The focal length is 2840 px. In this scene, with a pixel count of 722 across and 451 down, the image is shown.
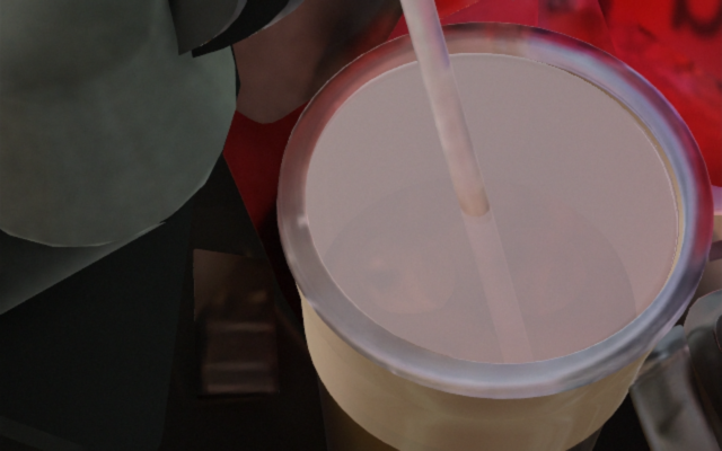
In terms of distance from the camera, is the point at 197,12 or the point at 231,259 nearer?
the point at 197,12

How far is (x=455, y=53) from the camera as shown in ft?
2.030

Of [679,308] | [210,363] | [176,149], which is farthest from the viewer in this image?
[210,363]

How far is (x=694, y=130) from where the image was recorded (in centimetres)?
67.1

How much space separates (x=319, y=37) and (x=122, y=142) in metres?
0.356

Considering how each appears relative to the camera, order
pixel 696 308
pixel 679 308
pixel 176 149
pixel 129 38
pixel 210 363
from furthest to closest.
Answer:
pixel 210 363
pixel 696 308
pixel 679 308
pixel 176 149
pixel 129 38

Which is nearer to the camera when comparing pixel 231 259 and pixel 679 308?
pixel 679 308

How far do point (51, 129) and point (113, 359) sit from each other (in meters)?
0.111

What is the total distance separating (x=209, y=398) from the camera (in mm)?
730

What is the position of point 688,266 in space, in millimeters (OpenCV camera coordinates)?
(68, 9, 588)

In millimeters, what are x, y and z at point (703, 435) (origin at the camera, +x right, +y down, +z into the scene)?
(75, 46, 619)

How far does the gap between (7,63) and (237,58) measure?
1.311 ft

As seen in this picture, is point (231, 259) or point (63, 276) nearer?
point (63, 276)

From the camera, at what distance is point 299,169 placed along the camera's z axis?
0.597 m

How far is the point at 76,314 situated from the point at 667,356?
0.250m

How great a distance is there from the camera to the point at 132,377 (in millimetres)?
407

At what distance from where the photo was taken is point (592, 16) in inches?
27.31

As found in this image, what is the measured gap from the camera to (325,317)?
582mm

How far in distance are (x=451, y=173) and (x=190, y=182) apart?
0.246 m

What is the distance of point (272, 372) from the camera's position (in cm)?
73.3

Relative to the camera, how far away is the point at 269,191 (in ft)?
2.470

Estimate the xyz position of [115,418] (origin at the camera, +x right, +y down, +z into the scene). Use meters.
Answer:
(-0.035, 0.027, 0.403)
